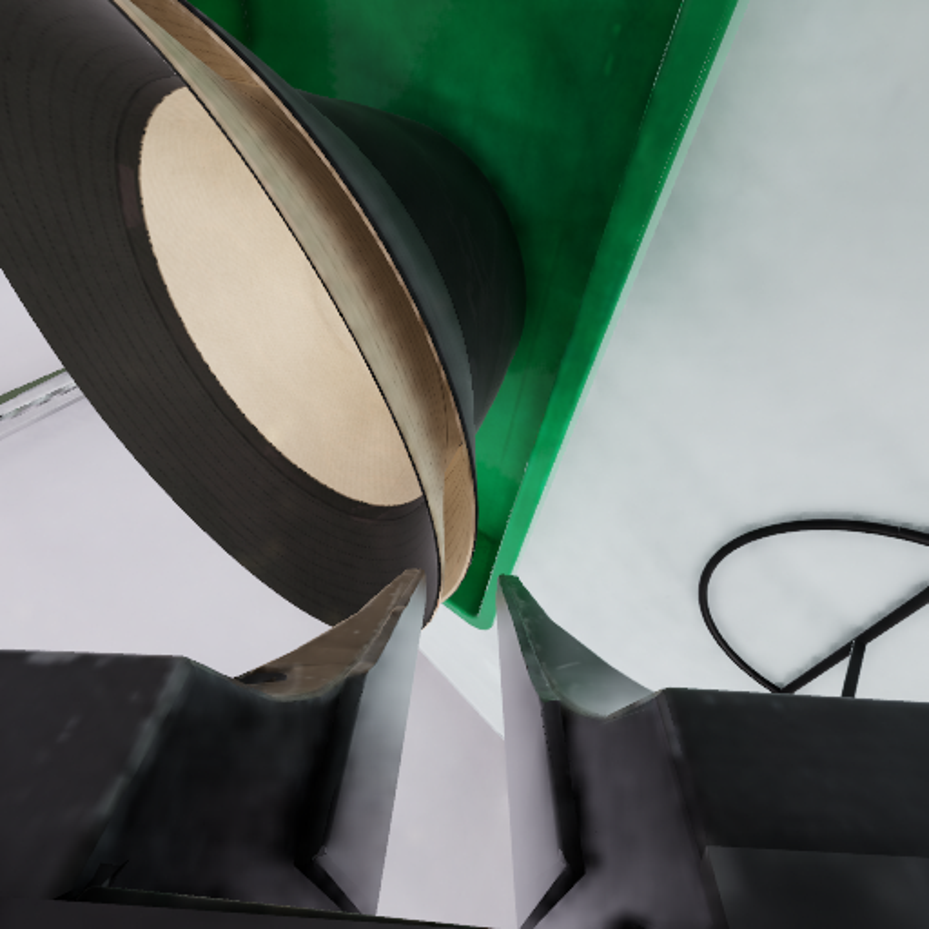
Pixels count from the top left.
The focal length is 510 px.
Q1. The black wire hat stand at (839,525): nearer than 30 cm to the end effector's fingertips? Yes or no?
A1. Yes

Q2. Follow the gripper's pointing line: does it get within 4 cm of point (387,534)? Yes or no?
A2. No

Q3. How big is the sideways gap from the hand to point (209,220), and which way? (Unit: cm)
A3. Left by 12.9 cm

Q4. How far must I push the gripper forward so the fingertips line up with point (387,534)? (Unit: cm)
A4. 6.4 cm

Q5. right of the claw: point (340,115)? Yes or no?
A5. No

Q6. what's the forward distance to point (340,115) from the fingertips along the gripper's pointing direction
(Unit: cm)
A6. 10.9 cm

